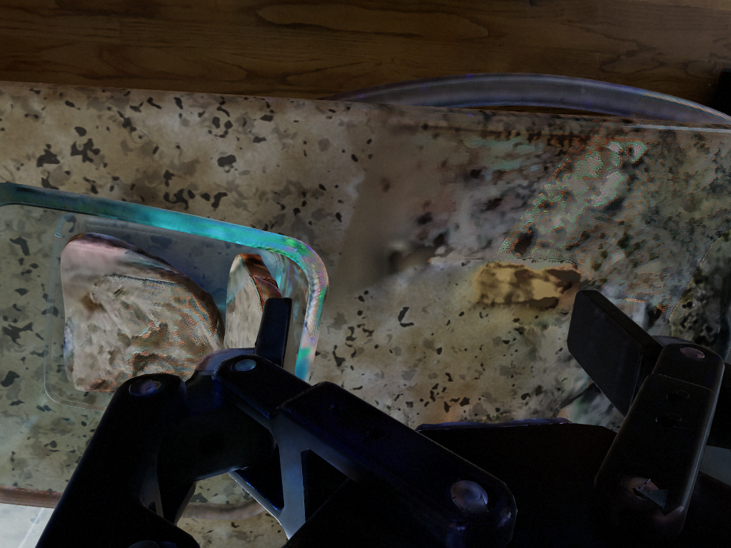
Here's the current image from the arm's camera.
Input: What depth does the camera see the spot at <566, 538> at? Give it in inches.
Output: Approximately 2.8 in.
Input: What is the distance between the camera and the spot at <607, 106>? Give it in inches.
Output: That's 16.4 in.
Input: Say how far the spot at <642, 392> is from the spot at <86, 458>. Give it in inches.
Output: It comes to 3.8 in.
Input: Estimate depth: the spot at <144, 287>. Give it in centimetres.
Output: The depth is 28.2 cm.
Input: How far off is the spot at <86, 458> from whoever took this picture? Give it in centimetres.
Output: About 8.4 cm from the camera.
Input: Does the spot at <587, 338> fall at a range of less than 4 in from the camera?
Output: no
